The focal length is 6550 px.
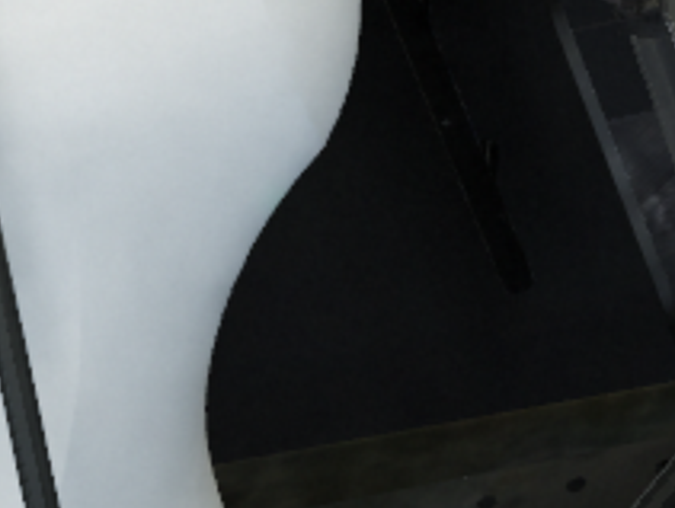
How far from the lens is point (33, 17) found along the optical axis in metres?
1.292

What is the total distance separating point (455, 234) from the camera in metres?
2.309

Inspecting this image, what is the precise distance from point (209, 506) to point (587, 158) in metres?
0.888

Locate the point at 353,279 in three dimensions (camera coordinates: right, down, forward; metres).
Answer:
(0.006, 0.009, 2.326)

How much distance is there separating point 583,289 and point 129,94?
3.380 ft

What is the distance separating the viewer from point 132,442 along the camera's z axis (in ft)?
4.445

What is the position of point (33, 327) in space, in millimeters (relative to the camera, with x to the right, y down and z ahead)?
(-61, 15, 1325)

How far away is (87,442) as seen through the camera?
1344 mm

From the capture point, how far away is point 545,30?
2.246 meters

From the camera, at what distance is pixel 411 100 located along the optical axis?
227.1 cm

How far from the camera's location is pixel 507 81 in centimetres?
226.2

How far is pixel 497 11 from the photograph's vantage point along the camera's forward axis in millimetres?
2242

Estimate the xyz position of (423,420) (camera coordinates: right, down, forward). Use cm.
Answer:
(3.1, 6.0, 236.7)

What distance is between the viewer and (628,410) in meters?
1.815
